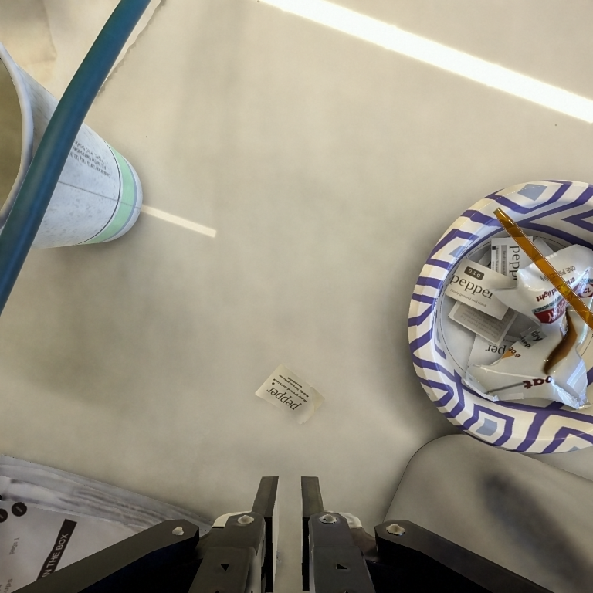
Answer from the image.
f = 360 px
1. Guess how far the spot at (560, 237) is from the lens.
22.0 centimetres.
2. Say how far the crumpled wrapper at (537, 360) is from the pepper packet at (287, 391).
15.1 centimetres.
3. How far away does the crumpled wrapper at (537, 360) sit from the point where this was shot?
21.2 centimetres.
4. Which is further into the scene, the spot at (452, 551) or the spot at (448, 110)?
The spot at (448, 110).
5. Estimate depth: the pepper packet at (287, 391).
23.9 centimetres.
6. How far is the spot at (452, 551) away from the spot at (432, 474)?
13.6 centimetres.
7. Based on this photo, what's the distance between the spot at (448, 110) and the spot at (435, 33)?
4.5 centimetres.
